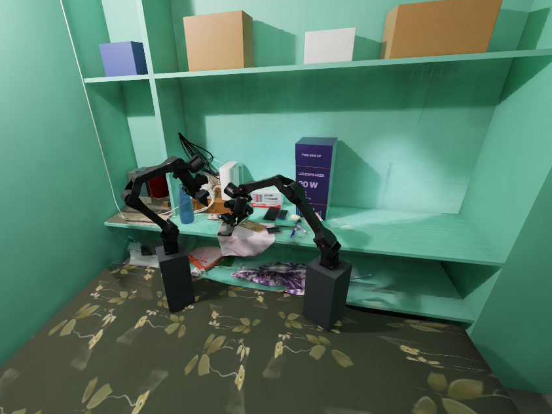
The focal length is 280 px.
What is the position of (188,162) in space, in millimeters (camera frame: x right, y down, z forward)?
(-417, -195, 1237)

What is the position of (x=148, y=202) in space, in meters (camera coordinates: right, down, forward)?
(-0.903, -0.028, 1.818)

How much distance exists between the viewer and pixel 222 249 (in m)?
1.503

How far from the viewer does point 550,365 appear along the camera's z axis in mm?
1537

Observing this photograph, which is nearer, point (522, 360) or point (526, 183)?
point (526, 183)

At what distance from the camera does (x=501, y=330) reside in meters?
1.488

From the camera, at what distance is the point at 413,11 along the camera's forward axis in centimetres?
122.0

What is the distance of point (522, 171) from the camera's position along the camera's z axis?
1310mm

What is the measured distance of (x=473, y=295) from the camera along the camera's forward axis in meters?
1.531

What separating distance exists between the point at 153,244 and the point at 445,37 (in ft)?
6.151

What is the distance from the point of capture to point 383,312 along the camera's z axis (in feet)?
6.764

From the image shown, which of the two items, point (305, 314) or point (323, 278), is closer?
point (323, 278)

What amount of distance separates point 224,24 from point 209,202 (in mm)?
894

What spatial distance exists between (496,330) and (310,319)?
876 millimetres

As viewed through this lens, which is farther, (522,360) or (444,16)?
(522,360)

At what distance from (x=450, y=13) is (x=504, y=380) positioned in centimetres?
174.6

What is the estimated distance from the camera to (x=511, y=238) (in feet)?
4.332
